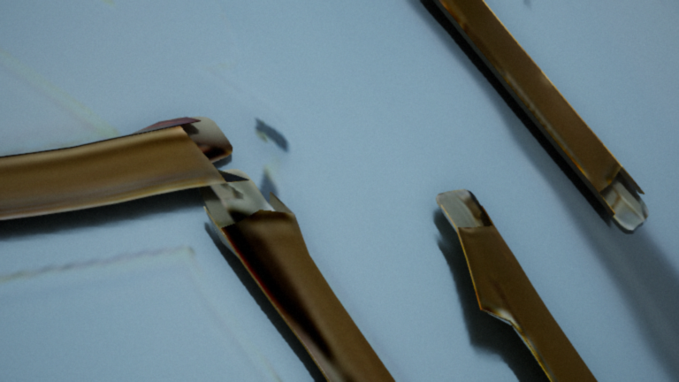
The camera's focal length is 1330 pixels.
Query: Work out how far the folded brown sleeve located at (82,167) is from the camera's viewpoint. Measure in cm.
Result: 38.3 cm.
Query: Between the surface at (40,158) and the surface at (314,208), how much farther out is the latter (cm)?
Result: 6.4 cm.
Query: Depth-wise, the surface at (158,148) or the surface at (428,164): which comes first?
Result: The surface at (158,148).
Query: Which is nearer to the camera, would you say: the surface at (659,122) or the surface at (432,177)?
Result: The surface at (432,177).
